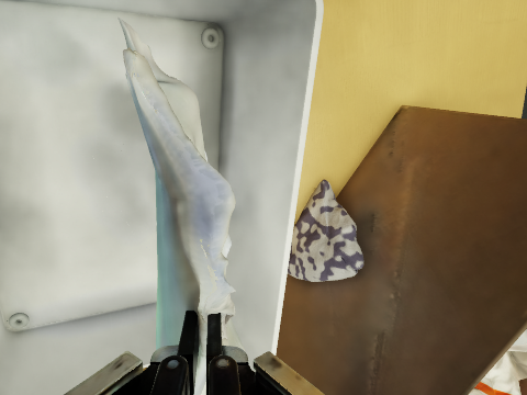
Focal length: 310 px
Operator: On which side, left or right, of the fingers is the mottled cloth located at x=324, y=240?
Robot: right
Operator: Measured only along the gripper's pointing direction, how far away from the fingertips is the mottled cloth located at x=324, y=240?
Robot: 25.7 cm
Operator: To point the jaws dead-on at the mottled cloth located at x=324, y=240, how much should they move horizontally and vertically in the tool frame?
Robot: right by 15.4 cm / down by 4.4 cm
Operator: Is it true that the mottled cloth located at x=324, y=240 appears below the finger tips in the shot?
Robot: no
